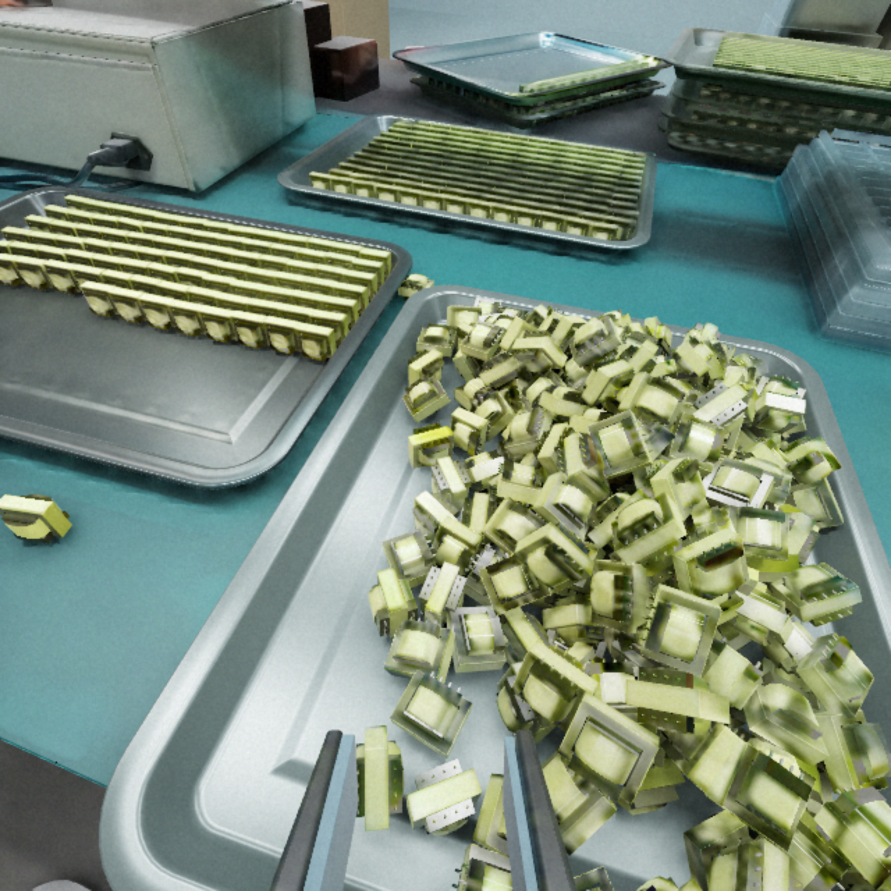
Prompt: I want to know the distance between the gripper fingertips and the component seen at 184,315.
Response: Approx. 34.6 cm.

Prompt: To center pixel 219,820 on the gripper's axis, what sideways and vertical motion is required?
Response: Left 7.8 cm and down 6.7 cm.

Prompt: Is it a move to the right to line the TCP up with pixel 291,581?
Response: No.

Prompt: Relative to the gripper, where exactly is the loose component seen at 435,803: left/right, above/below, ahead/behind?
Response: Right 0.0 cm, down 5.1 cm and forward 3.6 cm.

Prompt: how much left or right till im lined up with pixel 107,769
Response: Left 12.6 cm.

